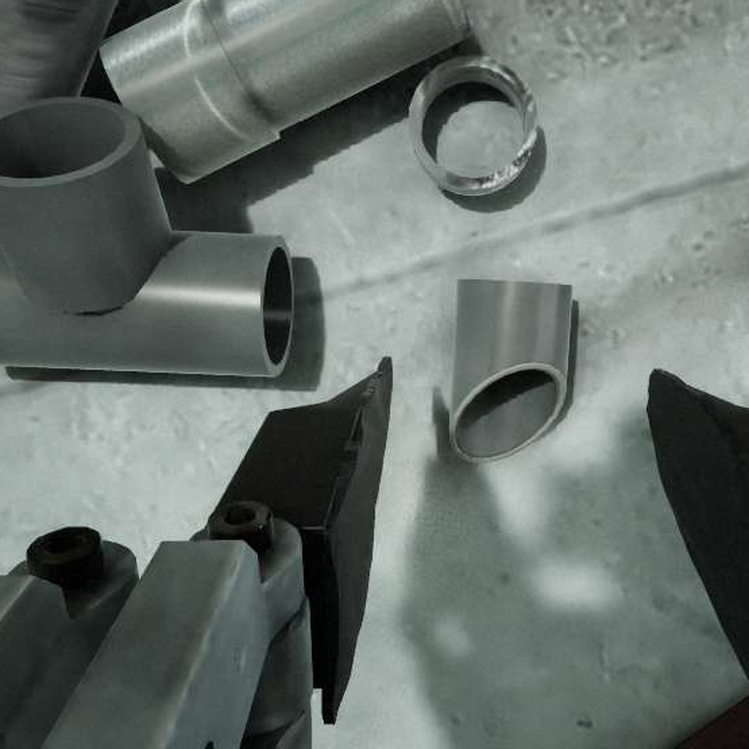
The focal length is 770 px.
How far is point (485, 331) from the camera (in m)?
0.141
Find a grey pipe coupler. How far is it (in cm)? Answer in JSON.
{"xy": [274, 31], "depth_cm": 13.1}
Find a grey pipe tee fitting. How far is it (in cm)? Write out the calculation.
Position in the image: (193, 298)
Endpoints: (121, 371), (132, 112)
Size in pixels = sqrt((132 - 121)^2 + (371 - 112)^2) = 259 px
Actual size: about 4.6 cm
Depth = focal length * actual size / size in pixels = 770 * 4.6 / 259 = 13.7 cm
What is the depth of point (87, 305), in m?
0.130
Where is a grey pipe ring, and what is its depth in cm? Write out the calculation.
Position in the image: (432, 89)
Endpoints: (446, 188), (497, 60)
Size in pixels = sqrt((497 - 446)^2 + (188 - 60)^2) = 138 px
Actual size: about 2.6 cm
Depth = focal length * actual size / size in pixels = 770 * 2.6 / 138 = 14.5 cm
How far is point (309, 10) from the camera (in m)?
0.131
